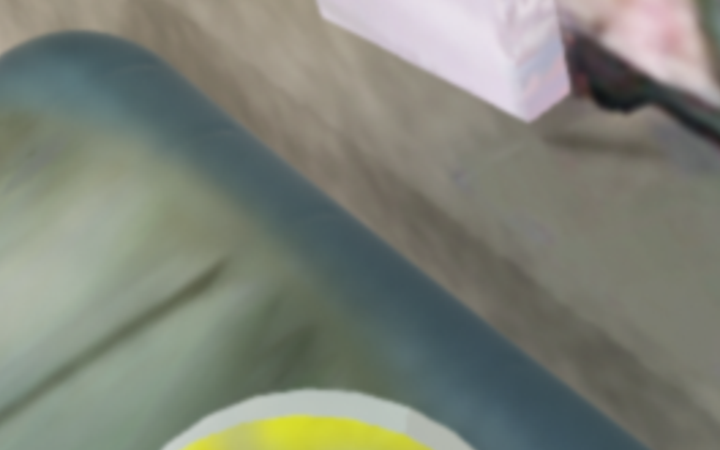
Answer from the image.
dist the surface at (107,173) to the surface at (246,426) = 36.3 centimetres
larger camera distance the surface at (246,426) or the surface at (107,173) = The surface at (107,173)
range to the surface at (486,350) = 45.8 centimetres
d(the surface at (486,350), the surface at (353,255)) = 5.4 centimetres
